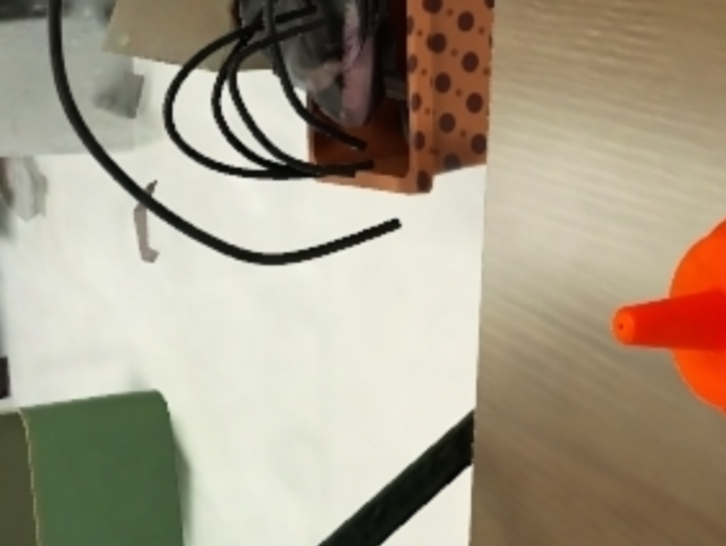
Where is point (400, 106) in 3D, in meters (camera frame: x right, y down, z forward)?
(0.039, -0.171, 1.842)

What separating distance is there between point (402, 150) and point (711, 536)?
1420 mm

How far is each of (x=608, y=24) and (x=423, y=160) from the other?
1138 mm

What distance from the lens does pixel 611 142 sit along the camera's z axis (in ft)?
1.545

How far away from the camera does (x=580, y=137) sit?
0.484 m

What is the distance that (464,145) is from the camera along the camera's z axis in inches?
65.11

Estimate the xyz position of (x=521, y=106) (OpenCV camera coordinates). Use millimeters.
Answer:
(45, -48, 512)

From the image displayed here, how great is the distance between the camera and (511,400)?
1.739ft

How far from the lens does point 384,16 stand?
1.617m

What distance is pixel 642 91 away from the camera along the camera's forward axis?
45.6cm

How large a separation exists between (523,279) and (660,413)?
74 millimetres

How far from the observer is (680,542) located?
0.455m

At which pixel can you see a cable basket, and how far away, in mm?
(348, 21), 1652 mm

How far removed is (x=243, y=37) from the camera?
1.603m
